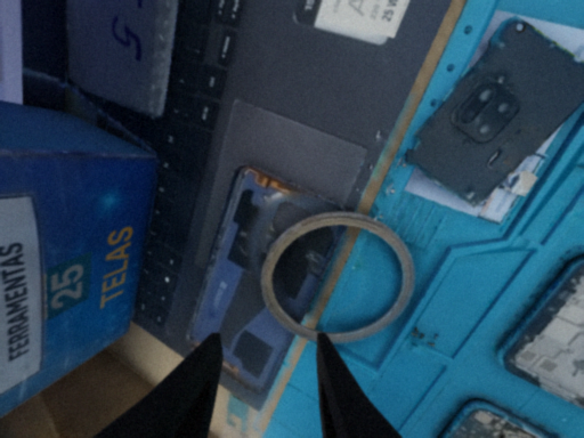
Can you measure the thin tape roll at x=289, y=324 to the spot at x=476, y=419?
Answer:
12.2 centimetres
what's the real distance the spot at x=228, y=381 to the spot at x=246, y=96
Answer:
21.6 centimetres
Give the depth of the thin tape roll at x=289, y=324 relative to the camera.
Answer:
15.1 centimetres
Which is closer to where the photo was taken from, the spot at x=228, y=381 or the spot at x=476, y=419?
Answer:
the spot at x=476, y=419
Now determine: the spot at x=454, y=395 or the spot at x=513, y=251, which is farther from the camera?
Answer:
the spot at x=454, y=395
